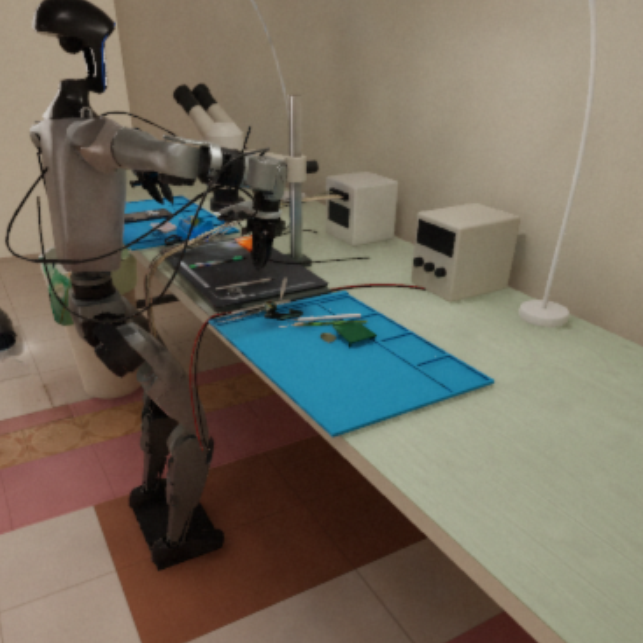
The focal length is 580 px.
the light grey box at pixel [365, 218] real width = 0.2m
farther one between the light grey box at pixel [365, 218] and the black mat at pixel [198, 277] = the light grey box
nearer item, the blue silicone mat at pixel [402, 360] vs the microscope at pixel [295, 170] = the blue silicone mat
